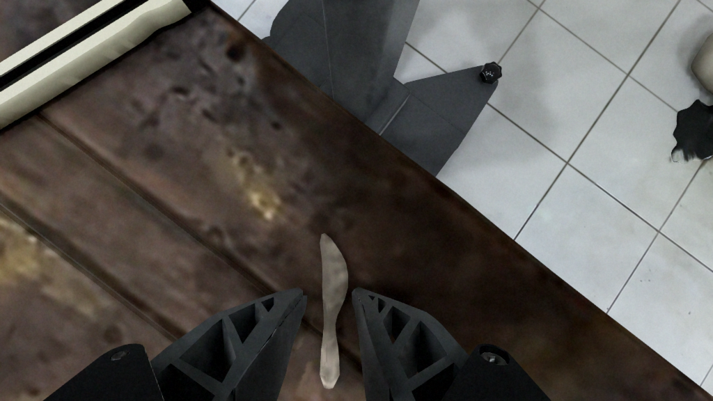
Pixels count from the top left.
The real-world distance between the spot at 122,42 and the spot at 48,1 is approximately 5 cm.
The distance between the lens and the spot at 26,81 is 11 cm.
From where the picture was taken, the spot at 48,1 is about 12 cm away.
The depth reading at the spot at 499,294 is 12 cm.
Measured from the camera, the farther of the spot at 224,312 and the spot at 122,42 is the spot at 122,42.
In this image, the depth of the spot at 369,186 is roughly 12 cm.
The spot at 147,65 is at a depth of 12 cm.
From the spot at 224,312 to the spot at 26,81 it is 13 cm.
